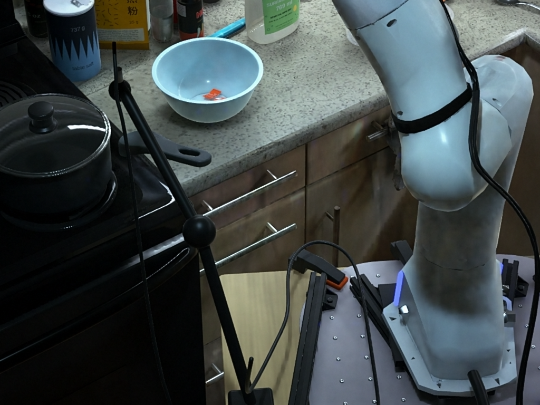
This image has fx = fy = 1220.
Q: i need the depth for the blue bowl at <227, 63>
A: Around 2.10 metres
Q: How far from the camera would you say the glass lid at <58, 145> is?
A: Around 1.76 metres
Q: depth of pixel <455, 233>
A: Around 1.57 metres
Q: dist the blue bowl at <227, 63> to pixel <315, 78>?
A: Around 0.16 metres
